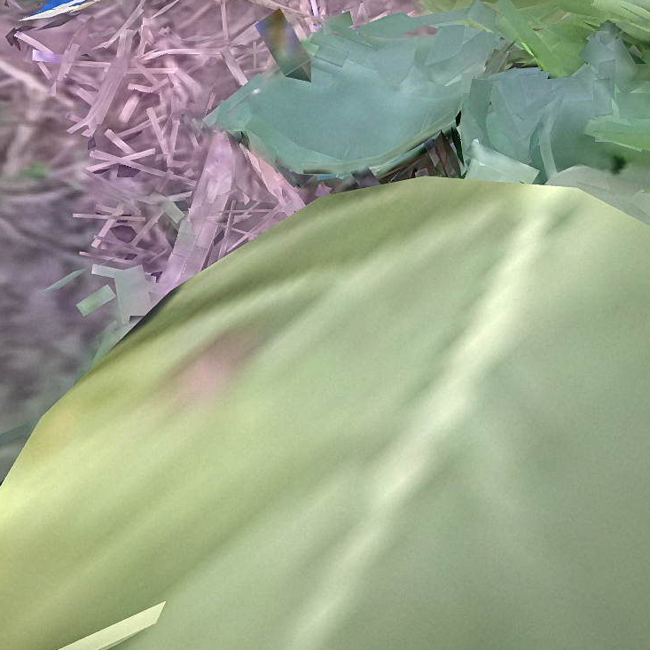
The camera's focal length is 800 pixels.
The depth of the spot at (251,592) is 8 centimetres.
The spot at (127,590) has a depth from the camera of 9 centimetres.
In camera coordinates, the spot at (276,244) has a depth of 13 centimetres.
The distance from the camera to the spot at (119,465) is 11 centimetres.
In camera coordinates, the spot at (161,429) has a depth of 11 centimetres.
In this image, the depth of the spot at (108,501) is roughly 10 centimetres.
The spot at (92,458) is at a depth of 11 centimetres.
